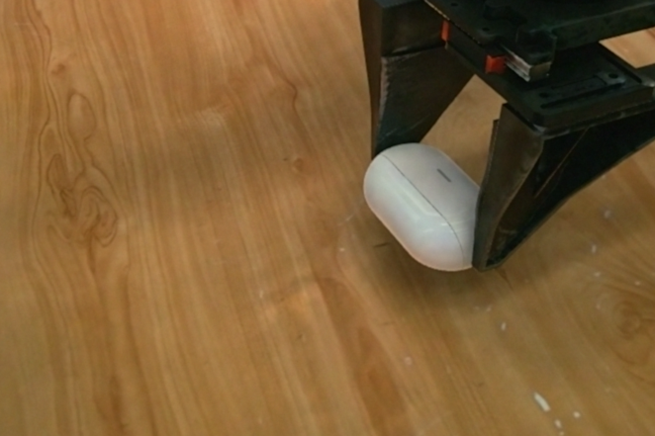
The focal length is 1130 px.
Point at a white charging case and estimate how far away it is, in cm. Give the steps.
Position in the image: (435, 202)
Endpoints: (396, 239), (463, 172)
Apparent size = √((463 − 396)² + (239 − 172)²) = 95 px
Physical size ≈ 3.9 cm
Distance = focal length × physical size ÷ apparent size = 1130 × 3.9 ÷ 95 = 46.4 cm
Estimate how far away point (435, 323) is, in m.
0.45
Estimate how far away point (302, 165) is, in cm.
54.7
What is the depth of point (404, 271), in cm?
48.0
